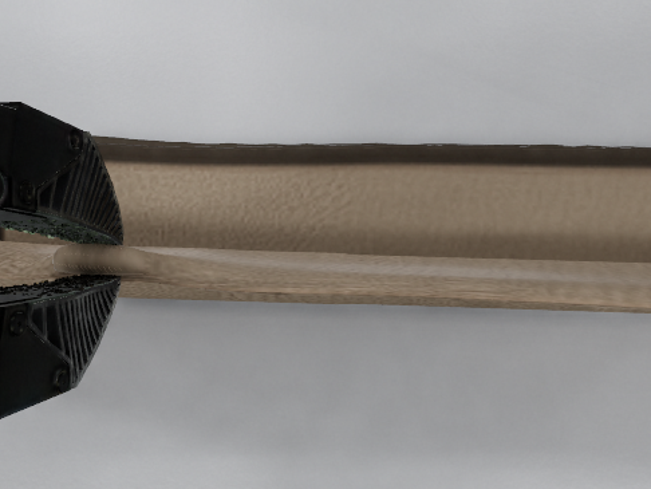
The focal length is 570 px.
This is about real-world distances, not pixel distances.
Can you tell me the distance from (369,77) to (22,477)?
264 mm

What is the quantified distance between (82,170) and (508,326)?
201mm

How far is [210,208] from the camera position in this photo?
0.940 feet

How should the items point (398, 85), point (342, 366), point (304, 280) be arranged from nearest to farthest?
1. point (304, 280)
2. point (342, 366)
3. point (398, 85)

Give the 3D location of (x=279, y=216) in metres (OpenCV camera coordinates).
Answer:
(-0.023, -0.014, 0.284)

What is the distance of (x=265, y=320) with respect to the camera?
280 millimetres

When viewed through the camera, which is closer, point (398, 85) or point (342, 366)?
point (342, 366)

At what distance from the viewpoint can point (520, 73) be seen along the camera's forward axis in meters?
0.291

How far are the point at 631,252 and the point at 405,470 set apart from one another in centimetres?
14.6

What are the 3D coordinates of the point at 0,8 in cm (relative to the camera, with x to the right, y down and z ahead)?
(-18.9, -13.7, 31.8)

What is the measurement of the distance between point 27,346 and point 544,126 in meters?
0.251

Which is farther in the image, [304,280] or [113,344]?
[113,344]

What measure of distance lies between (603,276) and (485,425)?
3.66 inches

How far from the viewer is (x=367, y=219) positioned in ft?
0.921

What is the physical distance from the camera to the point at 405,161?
284 millimetres

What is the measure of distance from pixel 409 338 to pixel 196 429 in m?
0.111

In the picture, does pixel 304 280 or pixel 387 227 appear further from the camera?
pixel 387 227

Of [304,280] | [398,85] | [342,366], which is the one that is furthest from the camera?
[398,85]

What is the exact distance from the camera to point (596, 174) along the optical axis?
0.277 m

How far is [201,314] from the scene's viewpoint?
282 millimetres

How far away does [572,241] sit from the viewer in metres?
0.273

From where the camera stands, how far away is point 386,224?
11.01 inches

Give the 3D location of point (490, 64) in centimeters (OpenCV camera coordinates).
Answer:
(8.6, -9.3, 29.3)
